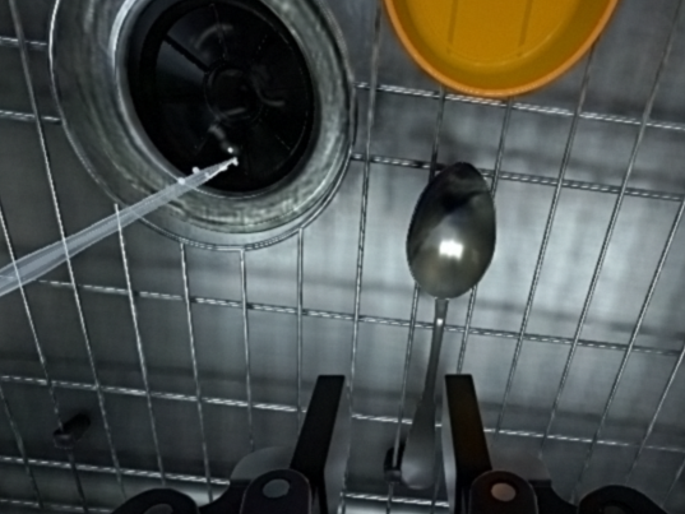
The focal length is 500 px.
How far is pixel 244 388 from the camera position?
28.5 cm

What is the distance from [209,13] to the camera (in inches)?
10.22

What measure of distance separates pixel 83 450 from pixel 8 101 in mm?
193

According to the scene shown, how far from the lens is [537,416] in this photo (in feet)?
0.86

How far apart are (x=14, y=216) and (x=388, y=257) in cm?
18.6

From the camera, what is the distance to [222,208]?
265mm

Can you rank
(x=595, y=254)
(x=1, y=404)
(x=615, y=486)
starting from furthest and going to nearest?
(x=1, y=404) → (x=595, y=254) → (x=615, y=486)

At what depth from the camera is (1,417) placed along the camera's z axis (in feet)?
1.02

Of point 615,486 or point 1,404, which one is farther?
point 1,404

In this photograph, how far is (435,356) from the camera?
0.23 m

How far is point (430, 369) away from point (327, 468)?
144mm

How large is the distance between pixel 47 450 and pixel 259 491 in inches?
11.54

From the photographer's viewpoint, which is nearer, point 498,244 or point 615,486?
point 615,486

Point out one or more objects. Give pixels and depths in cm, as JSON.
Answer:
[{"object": "steel spoon", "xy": [449, 208], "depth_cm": 21.0}]

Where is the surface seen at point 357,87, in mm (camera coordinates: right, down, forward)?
(8, -62, 209)

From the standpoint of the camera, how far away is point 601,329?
24.1 centimetres

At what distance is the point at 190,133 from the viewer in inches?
10.99

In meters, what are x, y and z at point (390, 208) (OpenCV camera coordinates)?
(0.026, -0.021, 0.249)
